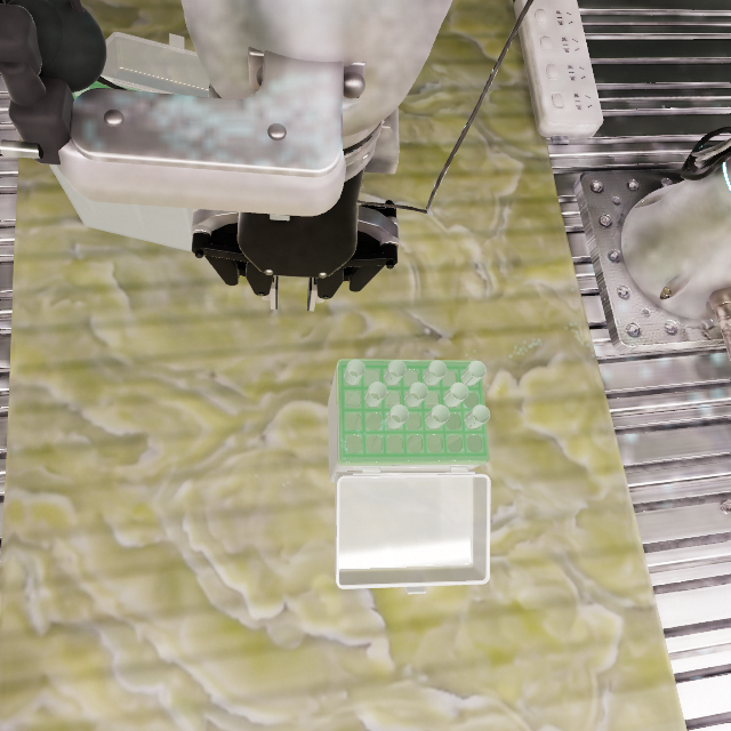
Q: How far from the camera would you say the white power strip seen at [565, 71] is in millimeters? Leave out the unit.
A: 804
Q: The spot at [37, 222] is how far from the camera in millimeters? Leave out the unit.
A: 683
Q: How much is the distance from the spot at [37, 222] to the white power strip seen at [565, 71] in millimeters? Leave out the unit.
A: 635
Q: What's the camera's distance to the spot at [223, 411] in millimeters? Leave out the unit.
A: 649
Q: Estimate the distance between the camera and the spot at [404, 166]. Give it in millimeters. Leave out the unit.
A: 764
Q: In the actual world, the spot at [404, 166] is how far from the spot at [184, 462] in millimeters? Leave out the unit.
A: 414
